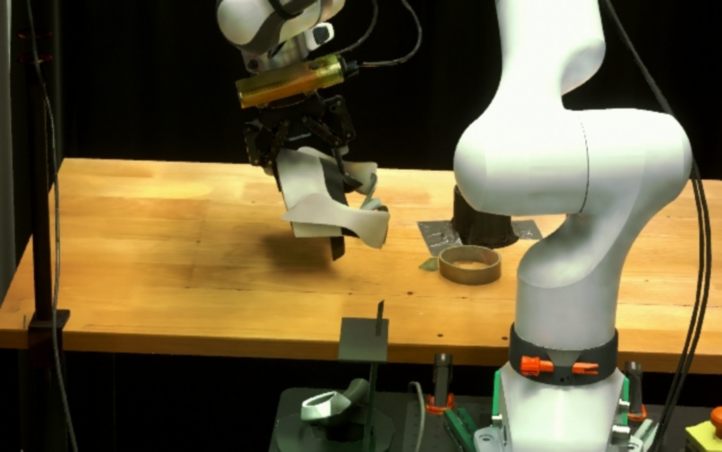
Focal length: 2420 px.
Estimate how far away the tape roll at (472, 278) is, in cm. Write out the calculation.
Physical size ≈ 10.9 cm
Edges: (421, 265), (502, 265)
Apparent size = 502 − 421 = 81 px
Distance = focal length × physical size ÷ apparent size = 2420 × 10.9 ÷ 81 = 325.7 cm
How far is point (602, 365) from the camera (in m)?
2.600
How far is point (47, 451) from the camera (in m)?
3.134
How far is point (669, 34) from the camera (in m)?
3.728
